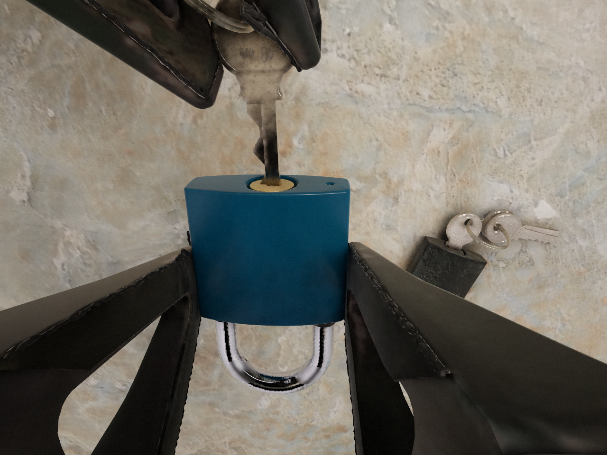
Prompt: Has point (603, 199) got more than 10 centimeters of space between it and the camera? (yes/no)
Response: Yes.

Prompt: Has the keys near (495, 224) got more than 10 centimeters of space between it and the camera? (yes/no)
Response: Yes.

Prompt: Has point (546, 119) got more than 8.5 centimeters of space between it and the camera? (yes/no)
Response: Yes.

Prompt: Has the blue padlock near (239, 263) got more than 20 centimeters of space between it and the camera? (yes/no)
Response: No.

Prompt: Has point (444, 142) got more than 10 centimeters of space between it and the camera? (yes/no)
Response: Yes.

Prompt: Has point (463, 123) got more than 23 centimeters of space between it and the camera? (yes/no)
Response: No.

